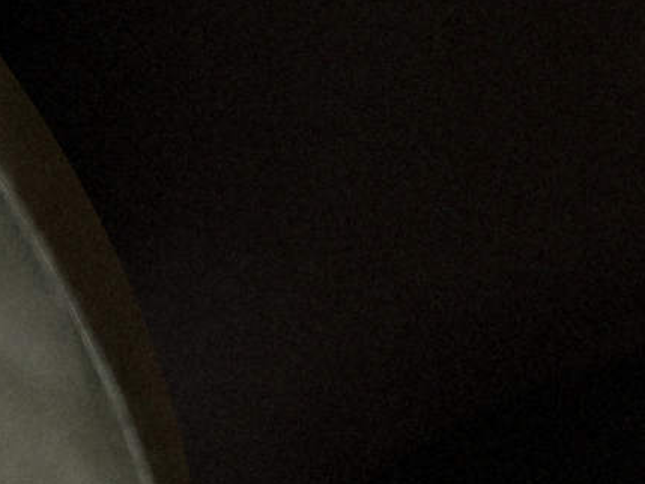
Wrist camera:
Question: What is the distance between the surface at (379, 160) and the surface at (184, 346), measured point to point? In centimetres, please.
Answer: My estimate is 4.2 cm.

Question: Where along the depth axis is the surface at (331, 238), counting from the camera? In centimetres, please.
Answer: The surface at (331, 238) sits about 14.0 cm away.

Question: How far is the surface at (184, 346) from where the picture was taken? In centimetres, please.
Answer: The camera is 15.3 cm from the surface at (184, 346).

